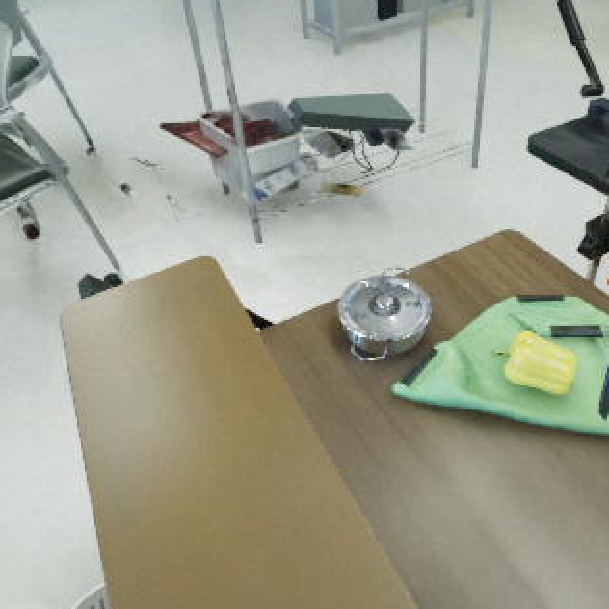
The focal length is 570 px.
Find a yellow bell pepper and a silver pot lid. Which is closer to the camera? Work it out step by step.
Yellow bell pepper: at (530, 367), depth ≈ 51.9 cm
Silver pot lid: at (394, 318), depth ≈ 59.6 cm
Depths: 51.9 < 59.6
Closer to the camera: yellow bell pepper
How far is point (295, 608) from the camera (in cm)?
30.3
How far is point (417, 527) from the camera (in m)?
0.454
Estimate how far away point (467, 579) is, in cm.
42.1
